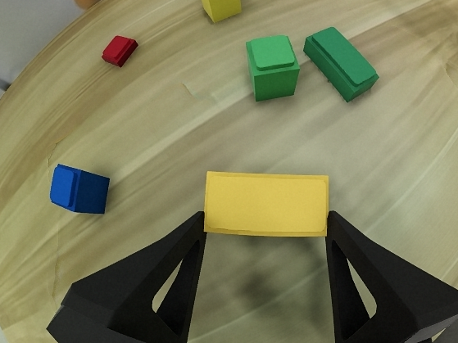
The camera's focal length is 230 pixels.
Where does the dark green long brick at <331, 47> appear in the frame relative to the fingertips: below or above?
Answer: Above
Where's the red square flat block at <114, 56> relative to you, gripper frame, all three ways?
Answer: Left: 6.1 inches, up: 3.2 inches, forward: 4.6 inches
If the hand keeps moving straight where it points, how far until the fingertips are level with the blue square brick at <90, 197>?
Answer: 0.7 inches
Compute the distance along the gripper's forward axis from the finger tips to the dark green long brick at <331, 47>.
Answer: 4.2 inches
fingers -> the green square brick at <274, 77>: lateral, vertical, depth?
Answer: Right: 0.1 inches, up: 2.3 inches, forward: 2.9 inches
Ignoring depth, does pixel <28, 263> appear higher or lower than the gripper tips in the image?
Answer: Lower
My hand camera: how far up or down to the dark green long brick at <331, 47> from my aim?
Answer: Up: 3.2 inches
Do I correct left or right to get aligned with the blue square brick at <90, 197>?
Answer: Left
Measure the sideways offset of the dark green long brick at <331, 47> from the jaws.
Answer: Right: 2.0 inches
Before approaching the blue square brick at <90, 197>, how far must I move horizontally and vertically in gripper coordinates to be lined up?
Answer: Left: 5.3 inches, down: 0.6 inches
